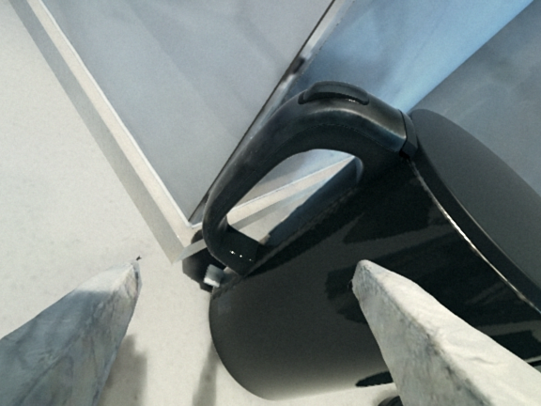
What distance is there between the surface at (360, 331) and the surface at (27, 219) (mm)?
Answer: Looks like 266 millimetres.
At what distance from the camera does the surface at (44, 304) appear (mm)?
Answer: About 198 millimetres from the camera.
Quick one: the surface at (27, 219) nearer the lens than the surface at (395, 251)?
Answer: No.
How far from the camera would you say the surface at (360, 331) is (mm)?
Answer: It's roughly 151 millimetres from the lens.
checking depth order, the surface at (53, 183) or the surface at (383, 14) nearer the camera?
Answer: The surface at (383, 14), by the look of it.
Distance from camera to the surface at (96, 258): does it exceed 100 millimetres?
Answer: Yes.
